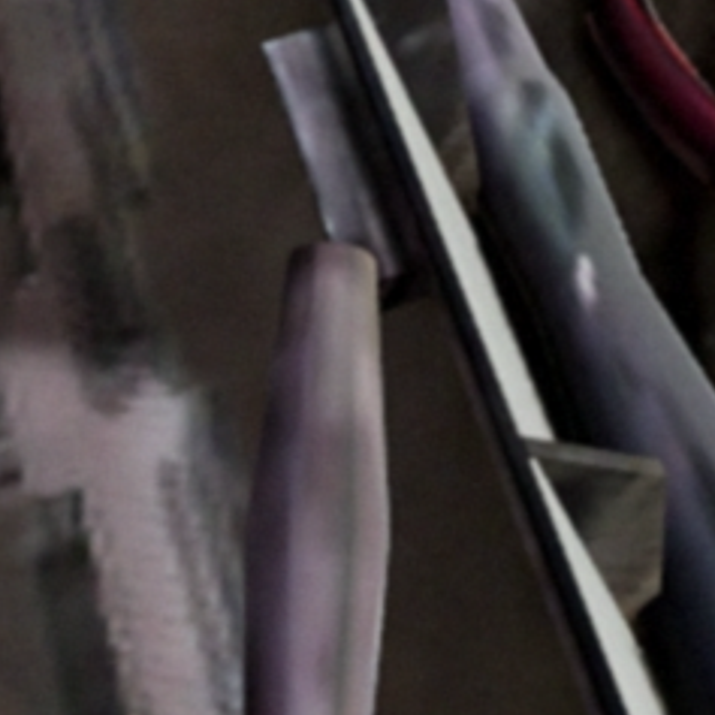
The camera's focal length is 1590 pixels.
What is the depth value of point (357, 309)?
It's about 0.098 m away.
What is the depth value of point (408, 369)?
It's about 0.291 m away.
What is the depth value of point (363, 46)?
It's about 0.186 m away.
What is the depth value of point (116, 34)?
It's about 0.336 m away.
